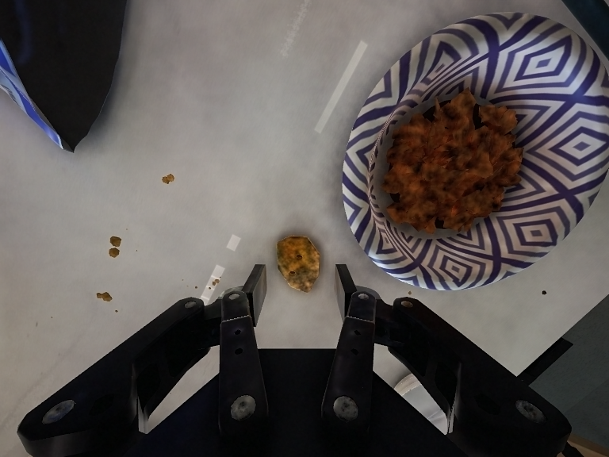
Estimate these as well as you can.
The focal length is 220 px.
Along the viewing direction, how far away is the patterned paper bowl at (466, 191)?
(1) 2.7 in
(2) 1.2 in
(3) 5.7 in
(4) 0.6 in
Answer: (3)
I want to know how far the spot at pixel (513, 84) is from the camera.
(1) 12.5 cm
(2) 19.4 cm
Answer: (1)
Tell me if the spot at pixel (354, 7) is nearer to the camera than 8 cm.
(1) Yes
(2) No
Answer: (2)
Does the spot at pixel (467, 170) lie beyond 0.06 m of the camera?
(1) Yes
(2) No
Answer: (1)
